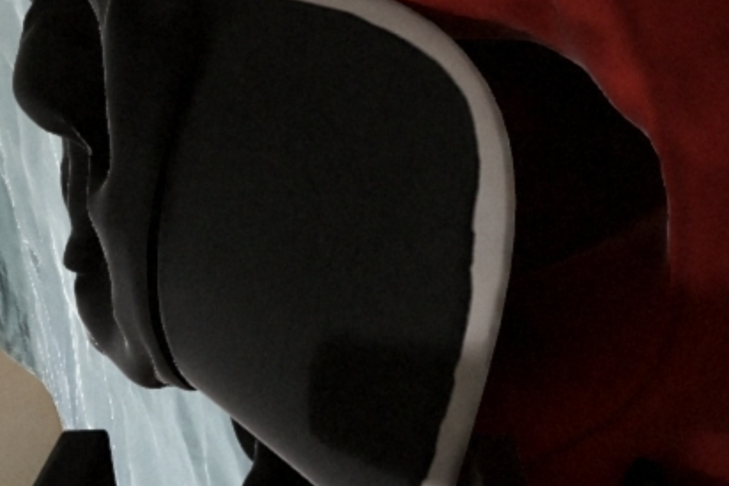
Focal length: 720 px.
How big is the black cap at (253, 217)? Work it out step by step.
True size ≈ 11.1 cm
Edges: (139, 385), (400, 3)
Apparent size = √((400 − 139)² + (385 − 3)²) = 463 px
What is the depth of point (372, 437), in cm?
12.8
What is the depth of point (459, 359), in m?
0.117
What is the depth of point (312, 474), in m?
0.151
